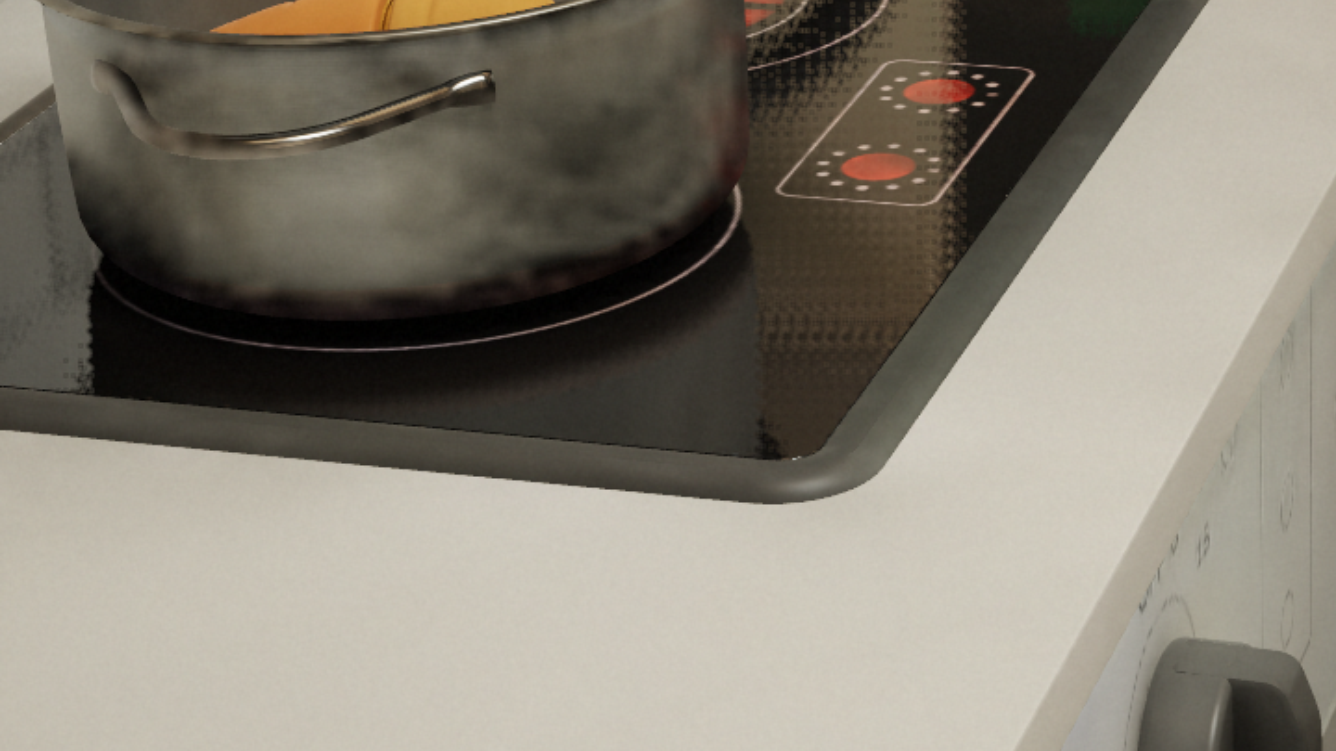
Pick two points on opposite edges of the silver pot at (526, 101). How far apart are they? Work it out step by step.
Actual span ≈ 10.9 cm
Edge pixels: (56, 93), (745, 30)
Span in pixels = √((745 - 56)² + (93 - 30)²) = 692 px
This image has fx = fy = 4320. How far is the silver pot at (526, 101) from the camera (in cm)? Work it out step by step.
Distance from the camera = focal length × actual span / span in pixels = 4320 × 10.9 / 692 = 68.0 cm
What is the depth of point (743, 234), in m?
0.710
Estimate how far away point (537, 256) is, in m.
0.671
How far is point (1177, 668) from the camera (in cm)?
67.2
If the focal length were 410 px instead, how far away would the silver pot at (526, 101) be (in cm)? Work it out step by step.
Distance from the camera = focal length × actual span / span in pixels = 410 × 10.9 / 692 = 6.5 cm
